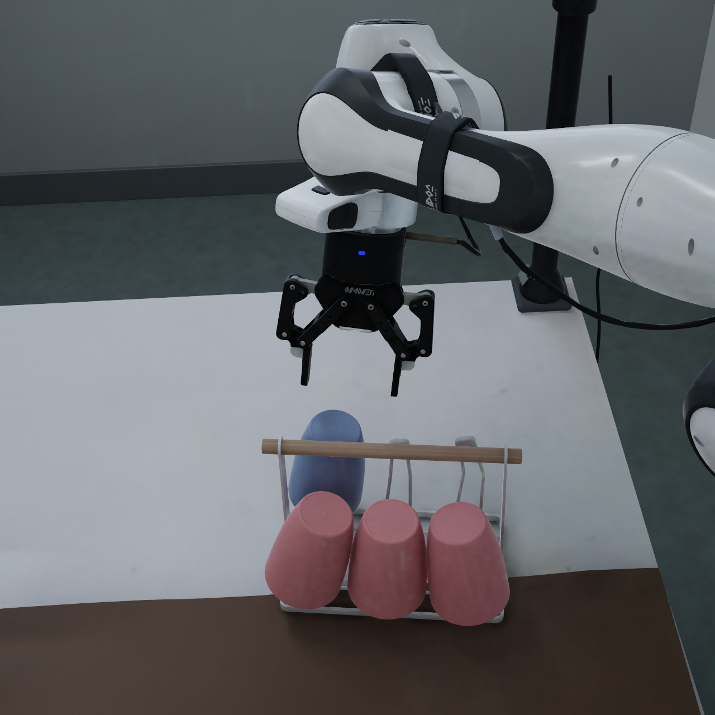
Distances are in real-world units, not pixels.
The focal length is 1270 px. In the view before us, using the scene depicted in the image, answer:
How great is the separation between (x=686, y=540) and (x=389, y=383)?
98.9 cm

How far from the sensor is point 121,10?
107.79 inches

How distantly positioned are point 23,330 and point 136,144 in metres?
1.447

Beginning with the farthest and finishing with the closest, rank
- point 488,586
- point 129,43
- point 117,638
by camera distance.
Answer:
point 129,43 > point 117,638 > point 488,586

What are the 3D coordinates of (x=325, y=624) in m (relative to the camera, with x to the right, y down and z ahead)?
(-0.032, 0.269, 1.279)

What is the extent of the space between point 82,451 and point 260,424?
0.678ft

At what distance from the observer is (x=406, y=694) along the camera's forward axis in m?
1.219

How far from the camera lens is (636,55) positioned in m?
2.894

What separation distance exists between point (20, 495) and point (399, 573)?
476mm

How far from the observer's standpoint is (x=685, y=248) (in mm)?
806

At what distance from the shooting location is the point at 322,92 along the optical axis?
98.8 centimetres

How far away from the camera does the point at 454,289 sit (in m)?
1.656

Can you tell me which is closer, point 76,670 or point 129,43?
point 76,670

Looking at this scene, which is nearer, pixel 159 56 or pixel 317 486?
pixel 317 486

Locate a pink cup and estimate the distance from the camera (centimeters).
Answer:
[462, 597], 118.3 centimeters

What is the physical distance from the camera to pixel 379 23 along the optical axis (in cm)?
107.4

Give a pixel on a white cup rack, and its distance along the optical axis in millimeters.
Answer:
(392, 452), 1205 millimeters

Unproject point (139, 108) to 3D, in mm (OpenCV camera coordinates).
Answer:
(-499, -572, 2907)

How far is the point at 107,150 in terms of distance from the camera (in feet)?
9.778
